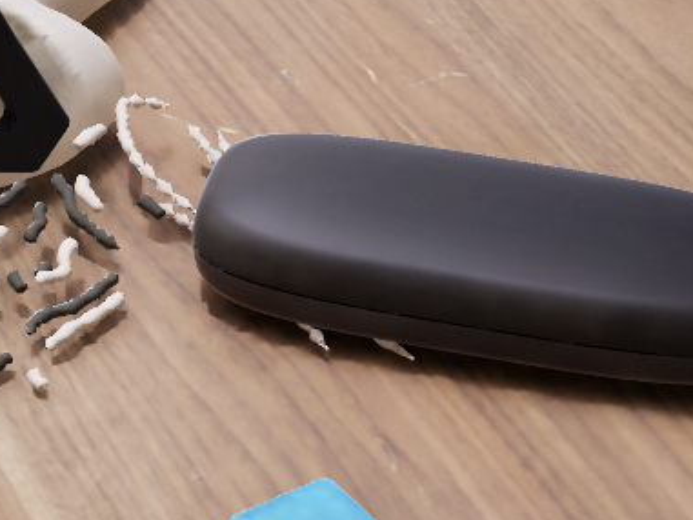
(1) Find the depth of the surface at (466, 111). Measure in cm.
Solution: 107.0 cm
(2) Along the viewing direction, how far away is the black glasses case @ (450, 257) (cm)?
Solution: 95.7 cm
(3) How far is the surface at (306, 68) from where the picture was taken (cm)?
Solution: 108.3 cm
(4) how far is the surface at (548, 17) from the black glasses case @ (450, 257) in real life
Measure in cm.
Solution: 17.7 cm
